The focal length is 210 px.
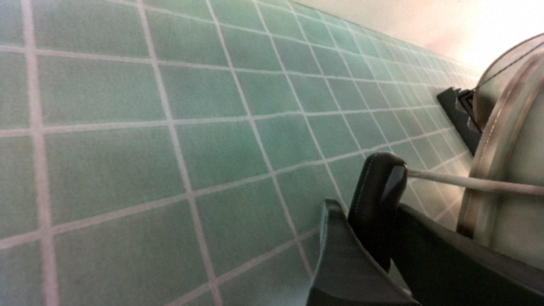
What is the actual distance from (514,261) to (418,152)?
19.3 centimetres

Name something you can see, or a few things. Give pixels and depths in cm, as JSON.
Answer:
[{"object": "black rack", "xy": [458, 113], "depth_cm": 31.5}]

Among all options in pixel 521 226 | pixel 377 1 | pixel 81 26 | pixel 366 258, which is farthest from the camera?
pixel 377 1

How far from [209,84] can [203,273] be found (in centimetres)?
10.3

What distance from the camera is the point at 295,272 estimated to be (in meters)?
0.11

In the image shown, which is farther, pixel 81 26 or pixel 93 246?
pixel 81 26

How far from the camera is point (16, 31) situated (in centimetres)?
9.1

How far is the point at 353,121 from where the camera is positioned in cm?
19.2

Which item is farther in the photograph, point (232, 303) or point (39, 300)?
point (232, 303)

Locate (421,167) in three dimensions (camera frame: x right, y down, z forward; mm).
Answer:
(156, 16, 219)

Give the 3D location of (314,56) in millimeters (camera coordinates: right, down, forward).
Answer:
(41, -94, 203)

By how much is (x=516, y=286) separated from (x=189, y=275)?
101 mm

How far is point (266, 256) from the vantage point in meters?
0.10

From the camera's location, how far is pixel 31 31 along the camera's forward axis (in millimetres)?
94

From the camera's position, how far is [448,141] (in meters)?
0.28

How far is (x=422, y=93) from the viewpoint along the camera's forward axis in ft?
1.03

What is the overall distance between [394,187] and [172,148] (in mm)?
103

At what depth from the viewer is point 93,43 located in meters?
0.10
